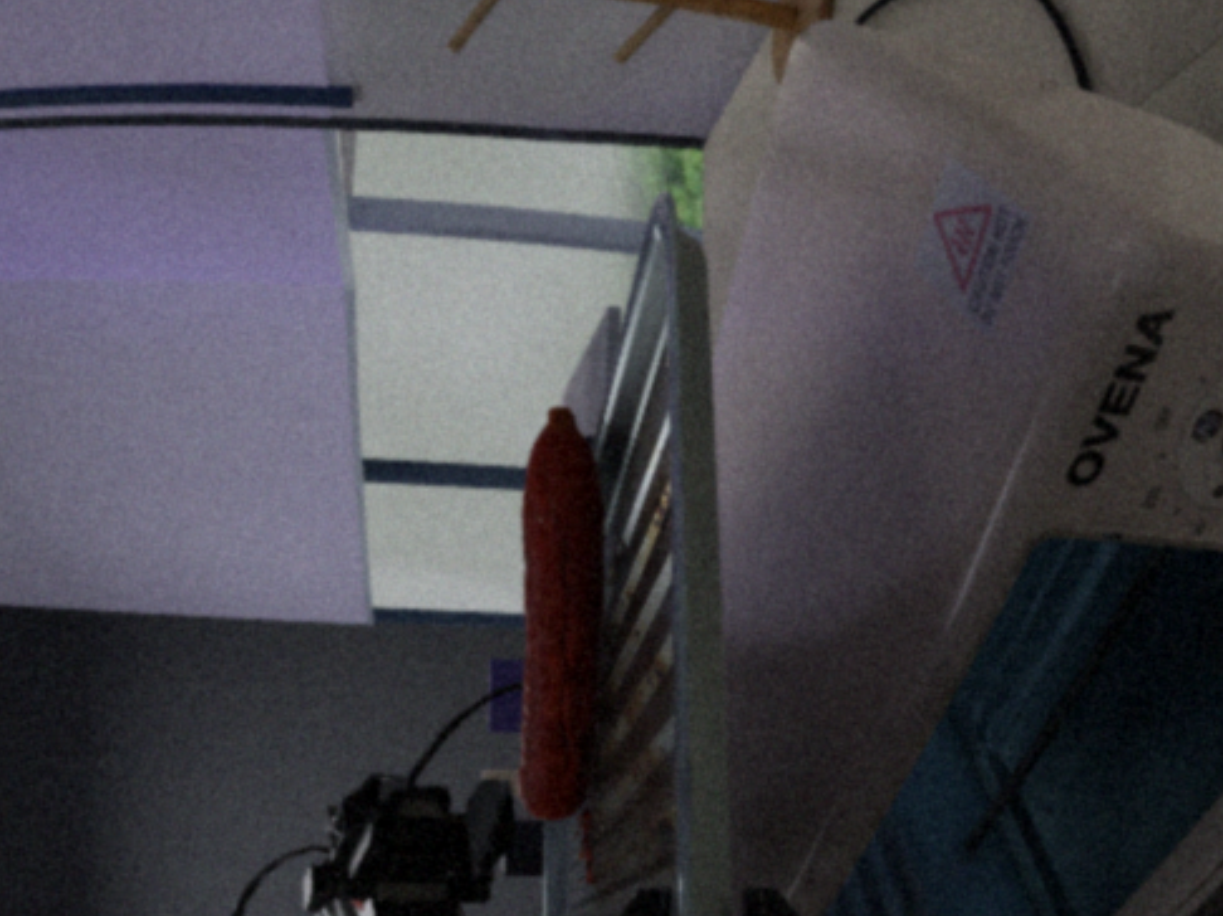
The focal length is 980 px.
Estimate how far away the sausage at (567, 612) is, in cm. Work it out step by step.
Actual span ≈ 1.7 cm
Opposite edges: (524, 612), (603, 613)
Span in pixels = √((603 - 524)² + (613 - 612)²) = 79 px
Depth = focal length × actual span / span in pixels = 980 × 1.7 / 79 = 21.1 cm
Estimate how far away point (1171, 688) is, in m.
0.32
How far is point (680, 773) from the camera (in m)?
0.10
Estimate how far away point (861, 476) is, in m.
0.21
